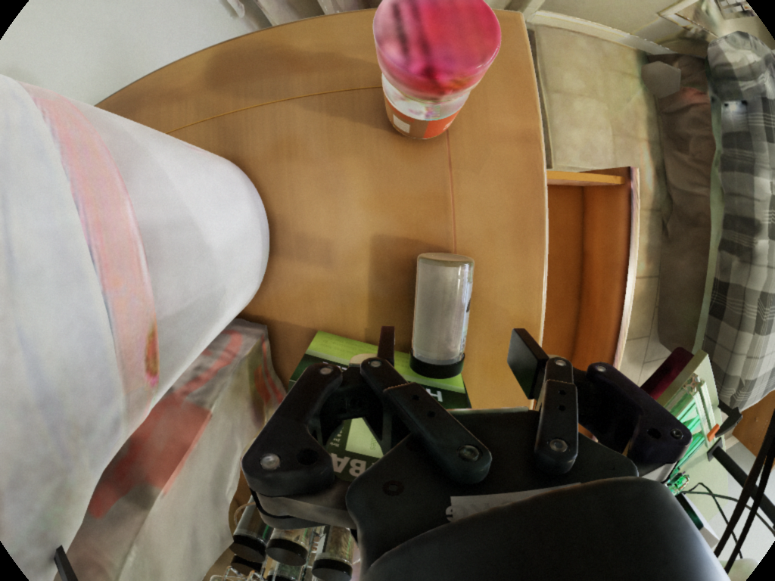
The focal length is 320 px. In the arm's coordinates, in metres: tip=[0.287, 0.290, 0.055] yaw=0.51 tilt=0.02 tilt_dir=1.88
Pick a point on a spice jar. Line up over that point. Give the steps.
Spice jar: pixel (449, 290)
Going straight down, the gripper lands at: (440, 310)
Gap right in the picture ≈ 0.005 m
Gap up in the picture ≈ 0.015 m
Picture right, in the arm's axes = (cos(yaw), sin(yaw)) = (cos(0.51), sin(0.51)) = (0.873, 0.488)
Picture up, in the arm's axes = (-sin(yaw), cos(yaw)) = (-0.488, 0.873)
Move = gap right * picture right + gap up * picture up = 0.005 * (0.873, 0.488) + 0.015 * (-0.488, 0.873) = (-0.003, 0.016) m
Target = tip + move = (0.287, 0.290) + (-0.003, 0.016) = (0.284, 0.306) m
Length of the move = sqrt((-0.003)^2 + 0.016^2) = 0.016 m
Lined up before moving (within 0.02 m)? 0.016 < 0.02, so yes
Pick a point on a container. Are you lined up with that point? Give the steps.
Container: pixel (427, 123)
Going straight down, the gripper lands at: (440, 310)
Gap right in the picture ≈ -0.015 m
Gap up in the picture ≈ 0.125 m
Picture right, in the arm's axes = (cos(yaw), sin(yaw)) = (cos(0.51), sin(0.51)) = (0.873, 0.488)
Picture up, in the arm's axes = (-sin(yaw), cos(yaw)) = (-0.488, 0.873)
Move = gap right * picture right + gap up * picture up = -0.015 * (0.873, 0.488) + 0.125 * (-0.488, 0.873) = (-0.074, 0.102) m
Target = tip + move = (0.287, 0.290) + (-0.074, 0.102) = (0.213, 0.392) m
Length of the move = sqrt((-0.074)^2 + 0.102^2) = 0.126 m
Lined up (within 0.02 m)? 0.126 >= 0.02, so no
